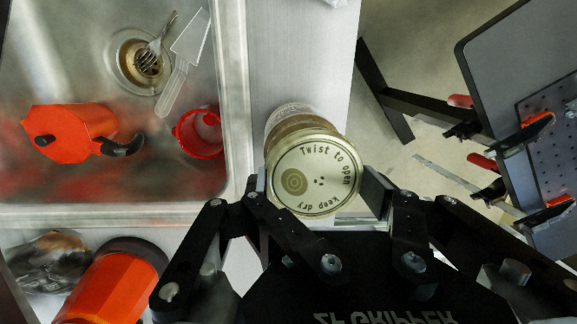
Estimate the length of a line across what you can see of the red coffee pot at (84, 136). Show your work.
Physical size ≈ 10.1 cm
Edge pixels: (80, 103), (82, 161)
Apparent size = √((82 − 80)² + (161 − 103)²) = 58 px
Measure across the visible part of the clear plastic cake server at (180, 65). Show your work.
Physical size ≈ 19.8 cm
Edge pixels: (164, 116), (198, 11)
Apparent size = √((198 − 164)² + (116 − 11)²) = 110 px
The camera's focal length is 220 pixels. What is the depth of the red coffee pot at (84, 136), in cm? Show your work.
Distance from the camera = focal length × physical size / apparent size = 220 × 10.1 / 58 = 38.3 cm
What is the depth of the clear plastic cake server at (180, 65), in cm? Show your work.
Distance from the camera = focal length × physical size / apparent size = 220 × 19.8 / 110 = 39.6 cm
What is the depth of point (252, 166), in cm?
28.5
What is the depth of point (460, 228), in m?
0.099
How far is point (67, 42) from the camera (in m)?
0.385
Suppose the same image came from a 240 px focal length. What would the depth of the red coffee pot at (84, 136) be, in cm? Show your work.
Distance from the camera = focal length × physical size / apparent size = 240 × 10.1 / 58 = 41.8 cm
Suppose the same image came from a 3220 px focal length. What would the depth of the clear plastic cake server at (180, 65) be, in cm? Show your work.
Distance from the camera = focal length × physical size / apparent size = 3220 × 19.8 / 110 = 579.6 cm
